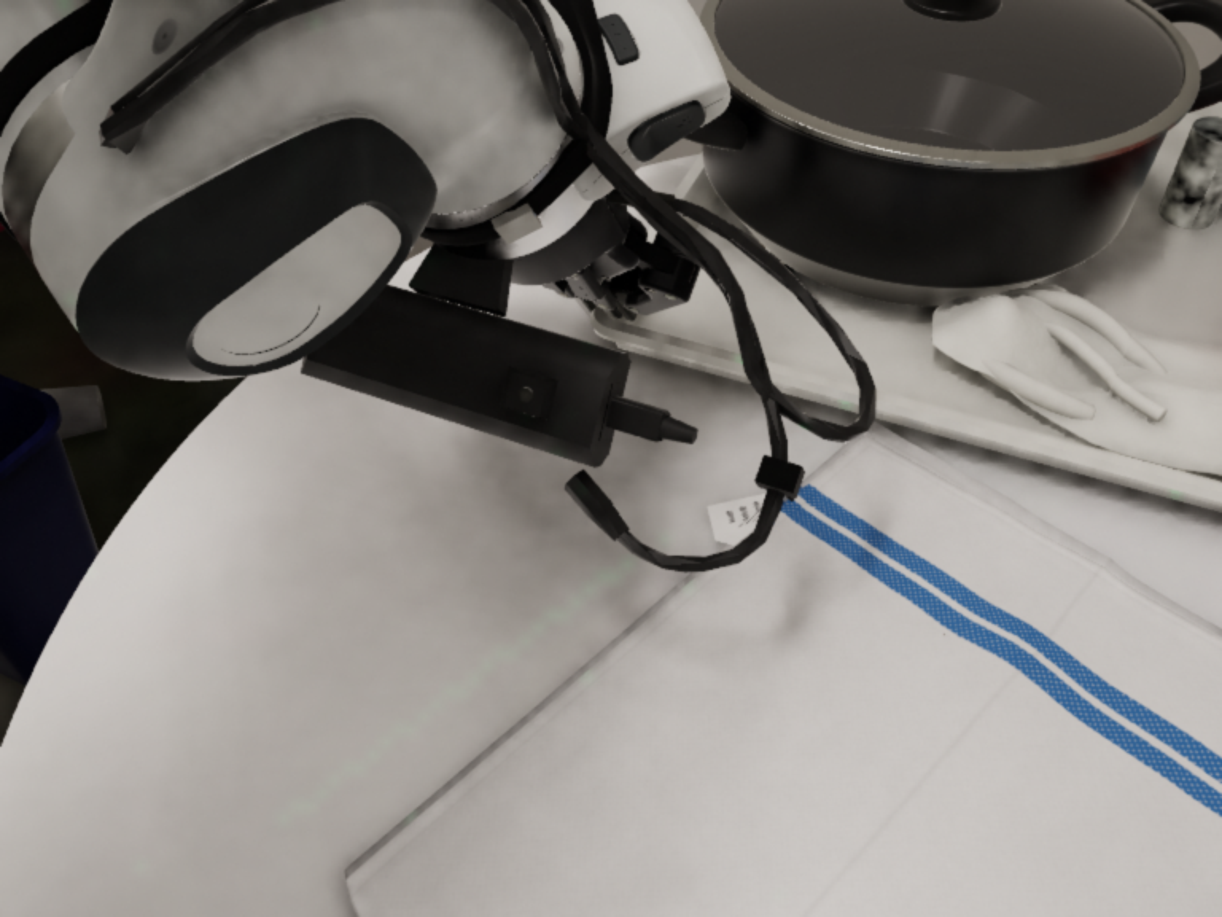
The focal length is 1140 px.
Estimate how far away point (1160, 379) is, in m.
0.560
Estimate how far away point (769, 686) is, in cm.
45.5
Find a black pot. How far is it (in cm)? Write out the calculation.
Position in the image: (762, 182)
Edge pixels: (712, 186), (1123, 227)
Size in pixels = √((1123 - 712)² + (227 - 186)²) = 413 px
True size ≈ 21.8 cm
Depth = focal length × true size / size in pixels = 1140 × 21.8 / 413 = 60.2 cm
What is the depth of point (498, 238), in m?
0.405
